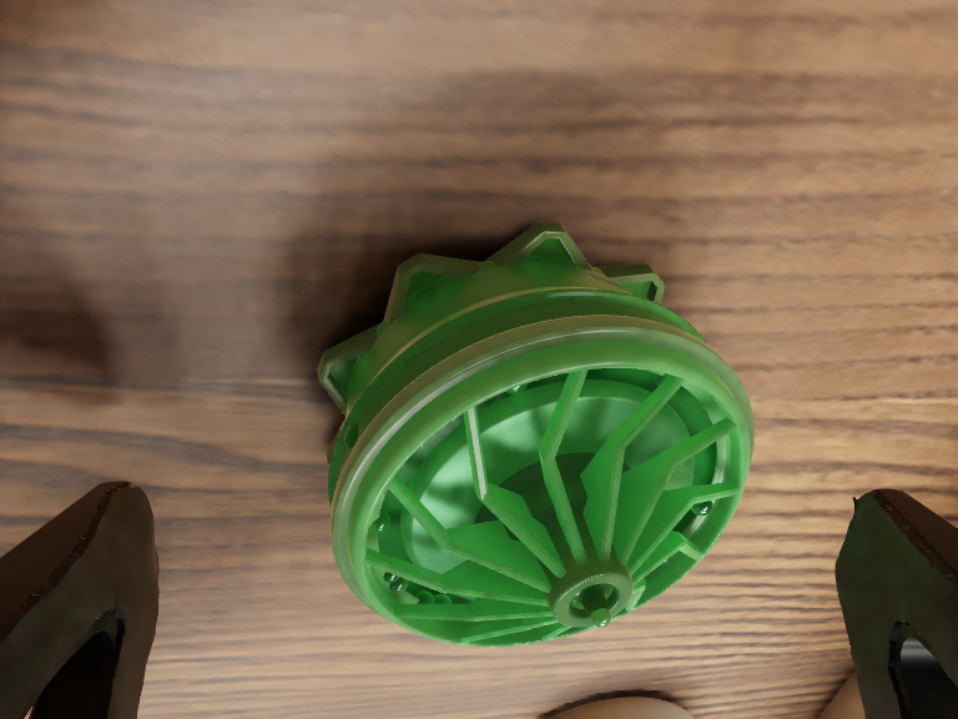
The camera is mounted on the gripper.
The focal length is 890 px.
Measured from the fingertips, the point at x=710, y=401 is 1.1 in away.
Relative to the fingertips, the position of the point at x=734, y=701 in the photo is lower.
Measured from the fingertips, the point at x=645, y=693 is 4.2 in away.
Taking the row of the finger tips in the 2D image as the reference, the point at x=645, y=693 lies below it.
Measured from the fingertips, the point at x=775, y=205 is 2.2 in away.
